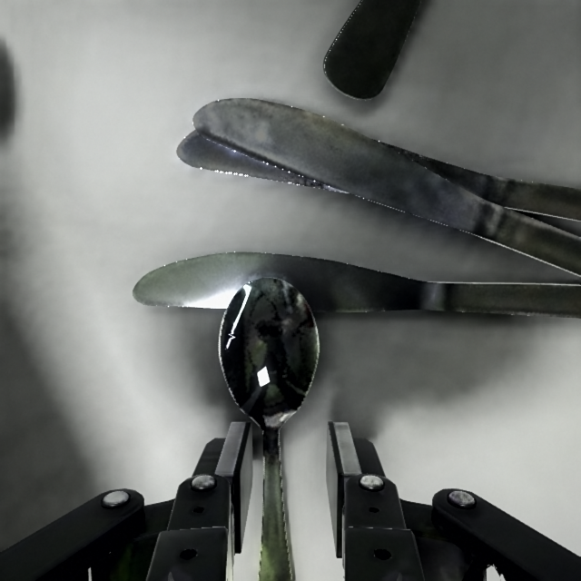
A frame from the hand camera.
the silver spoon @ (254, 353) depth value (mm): 141
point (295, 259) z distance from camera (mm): 147
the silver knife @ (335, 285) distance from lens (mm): 149
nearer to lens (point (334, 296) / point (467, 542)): point (467, 542)
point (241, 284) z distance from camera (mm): 149
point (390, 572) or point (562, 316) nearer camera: point (390, 572)
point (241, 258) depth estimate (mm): 148
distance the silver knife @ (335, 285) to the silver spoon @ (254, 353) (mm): 34
